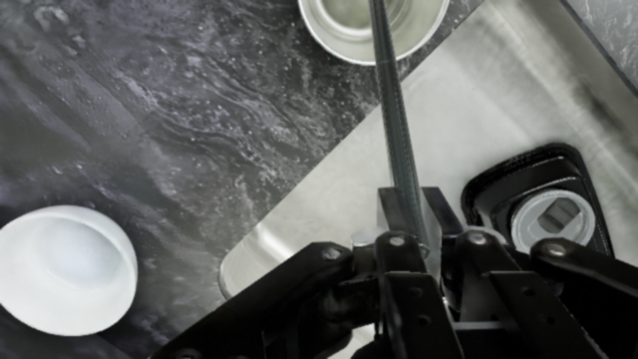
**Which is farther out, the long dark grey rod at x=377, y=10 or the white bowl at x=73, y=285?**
white bowl

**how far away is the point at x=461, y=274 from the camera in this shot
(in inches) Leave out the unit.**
5

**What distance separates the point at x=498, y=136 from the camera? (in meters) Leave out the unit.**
0.56

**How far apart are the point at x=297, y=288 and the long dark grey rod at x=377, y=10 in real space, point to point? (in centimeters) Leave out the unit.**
19

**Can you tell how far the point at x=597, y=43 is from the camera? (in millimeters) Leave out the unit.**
390

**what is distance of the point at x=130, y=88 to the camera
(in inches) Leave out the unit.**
15

